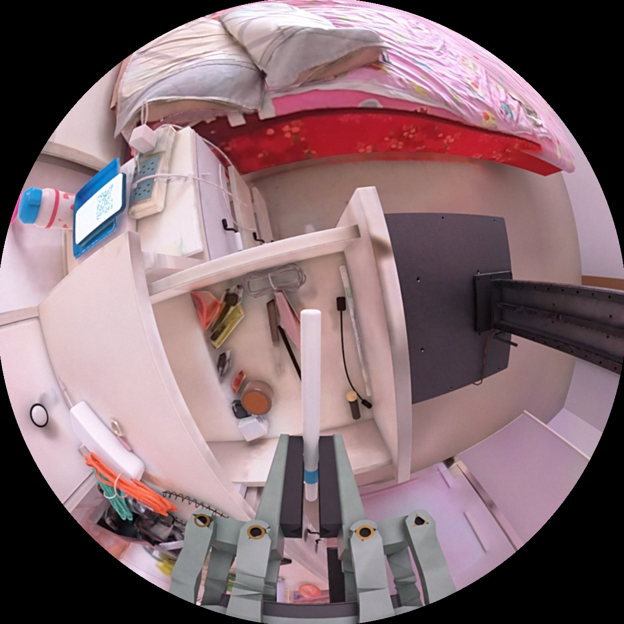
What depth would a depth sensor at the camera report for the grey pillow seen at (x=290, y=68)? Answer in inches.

The camera is 10.1 in from the grey pillow seen at (x=290, y=68).

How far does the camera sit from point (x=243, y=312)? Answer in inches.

About 10.6 in from the camera.

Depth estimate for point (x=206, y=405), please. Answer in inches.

Roughly 11.6 in.

